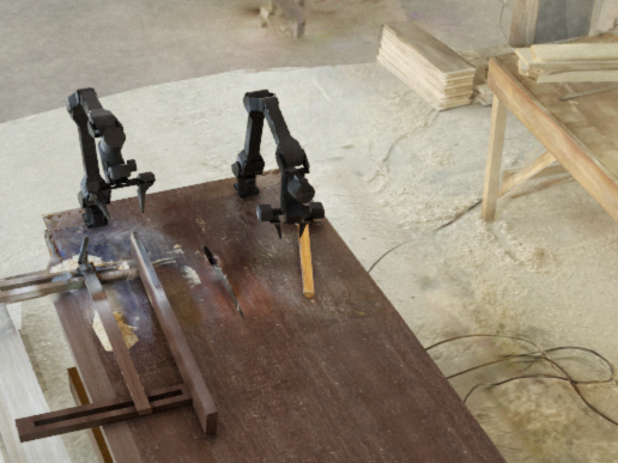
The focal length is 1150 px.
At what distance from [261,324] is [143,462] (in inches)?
22.17

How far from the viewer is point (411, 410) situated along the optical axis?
289.0cm

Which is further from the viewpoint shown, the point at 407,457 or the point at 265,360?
the point at 265,360

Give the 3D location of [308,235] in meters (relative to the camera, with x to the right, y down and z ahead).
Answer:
(-0.002, 0.011, 3.409)

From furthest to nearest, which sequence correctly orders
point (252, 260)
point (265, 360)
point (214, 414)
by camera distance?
point (252, 260)
point (265, 360)
point (214, 414)

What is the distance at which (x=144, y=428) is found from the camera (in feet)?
9.154

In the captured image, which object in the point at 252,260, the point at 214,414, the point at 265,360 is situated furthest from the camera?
the point at 252,260

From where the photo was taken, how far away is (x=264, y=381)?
294.3 cm

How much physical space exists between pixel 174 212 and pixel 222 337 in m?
0.576

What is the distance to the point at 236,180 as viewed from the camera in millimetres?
3645

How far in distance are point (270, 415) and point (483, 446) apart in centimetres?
52.9

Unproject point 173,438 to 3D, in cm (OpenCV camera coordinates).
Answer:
(-32.7, 49.9, 277.1)

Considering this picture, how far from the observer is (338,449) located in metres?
2.775

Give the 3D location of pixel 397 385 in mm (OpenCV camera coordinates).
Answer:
(227, 398, 2958)

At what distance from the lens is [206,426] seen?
276.1 cm

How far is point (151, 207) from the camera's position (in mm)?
3502

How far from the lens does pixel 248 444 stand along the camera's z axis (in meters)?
2.770

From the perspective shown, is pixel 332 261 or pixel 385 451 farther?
pixel 332 261

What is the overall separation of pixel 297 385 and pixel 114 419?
1.540 ft

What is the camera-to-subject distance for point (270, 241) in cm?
340.6

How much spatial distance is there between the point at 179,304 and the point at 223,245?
0.288m

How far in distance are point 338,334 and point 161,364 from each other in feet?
1.584
